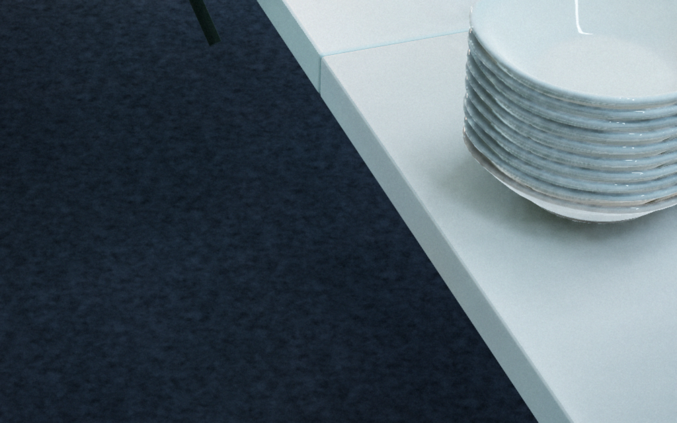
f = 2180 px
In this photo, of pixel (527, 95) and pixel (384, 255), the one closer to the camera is pixel (527, 95).
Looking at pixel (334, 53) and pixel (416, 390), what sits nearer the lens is pixel (334, 53).
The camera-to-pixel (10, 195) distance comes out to 2.4 m.
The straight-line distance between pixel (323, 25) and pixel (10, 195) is 1.2 m.
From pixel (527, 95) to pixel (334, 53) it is 0.2 m.
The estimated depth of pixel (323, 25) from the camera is 1.2 m.
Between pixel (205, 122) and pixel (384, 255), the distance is 0.3 m.
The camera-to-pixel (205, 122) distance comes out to 2.5 m.
